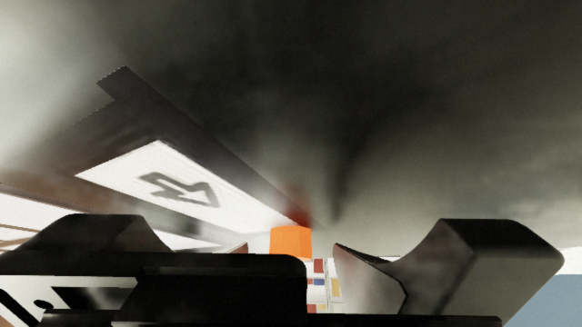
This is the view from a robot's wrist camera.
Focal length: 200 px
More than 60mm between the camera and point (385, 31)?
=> no
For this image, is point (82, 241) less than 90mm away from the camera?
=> yes
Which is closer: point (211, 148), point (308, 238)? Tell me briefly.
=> Should be point (211, 148).
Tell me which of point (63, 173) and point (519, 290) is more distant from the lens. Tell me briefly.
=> It would be point (63, 173).
